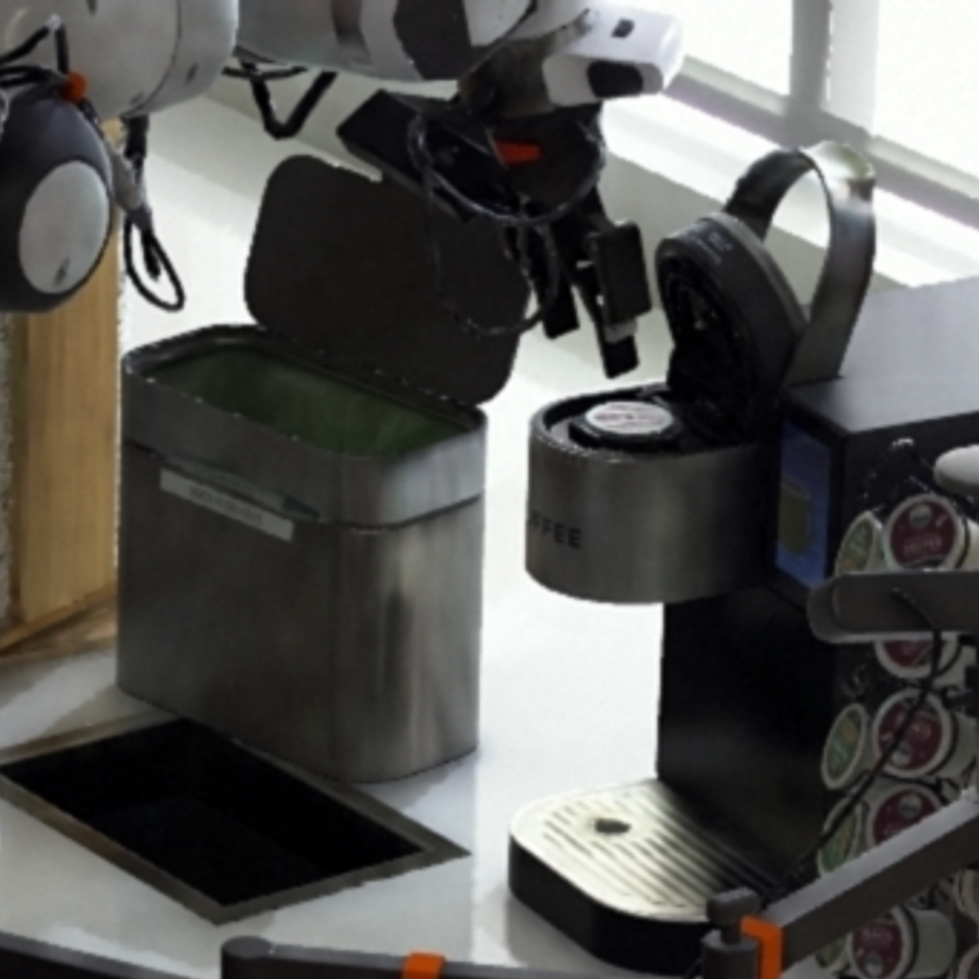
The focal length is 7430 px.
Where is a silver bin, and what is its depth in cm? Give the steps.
Position in the image: (305, 480)
Edge pixels: (279, 757), (338, 166)
Span in pixels = sqrt((338 - 279)^2 + (757 - 166)^2) = 594 px
Actual span ≈ 37.3 cm
Depth = focal length * actual span / span in pixels = 7430 * 37.3 / 594 = 466.6 cm
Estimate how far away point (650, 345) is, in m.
5.32
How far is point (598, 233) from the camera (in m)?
4.19
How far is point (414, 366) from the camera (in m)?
4.59
